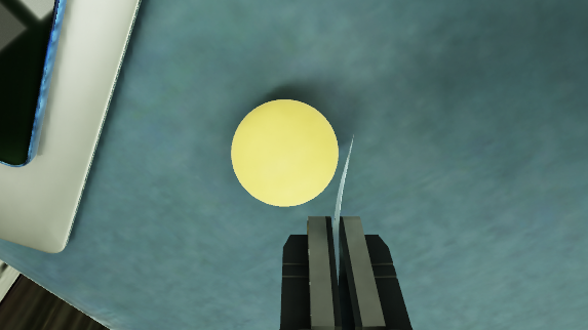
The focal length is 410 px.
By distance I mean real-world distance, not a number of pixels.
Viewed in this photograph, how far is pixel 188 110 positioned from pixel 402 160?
12.0 cm

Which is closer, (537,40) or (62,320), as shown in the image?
(537,40)

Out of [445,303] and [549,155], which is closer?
[549,155]

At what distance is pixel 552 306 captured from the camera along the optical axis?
30.5 cm

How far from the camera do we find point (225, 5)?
0.588 ft

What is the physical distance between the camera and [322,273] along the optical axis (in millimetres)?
100

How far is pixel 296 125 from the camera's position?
0.17 m

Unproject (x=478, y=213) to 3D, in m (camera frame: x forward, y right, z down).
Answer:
(0.251, 0.113, 0.030)

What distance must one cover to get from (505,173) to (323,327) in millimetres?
186

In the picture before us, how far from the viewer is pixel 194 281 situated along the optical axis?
290 millimetres

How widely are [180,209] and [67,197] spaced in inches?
2.49

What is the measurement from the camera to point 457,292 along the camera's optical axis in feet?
0.97

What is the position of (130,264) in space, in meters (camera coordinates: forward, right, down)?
(0.280, -0.113, 0.069)

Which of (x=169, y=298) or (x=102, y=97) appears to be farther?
(x=169, y=298)

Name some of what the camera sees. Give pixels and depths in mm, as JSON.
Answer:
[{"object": "curved strip", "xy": [334, 231], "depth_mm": 122}, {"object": "yellow ball", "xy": [283, 141], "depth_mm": 169}]

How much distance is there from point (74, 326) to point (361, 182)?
791 mm

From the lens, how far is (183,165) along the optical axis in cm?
23.0

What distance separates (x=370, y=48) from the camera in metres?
0.19
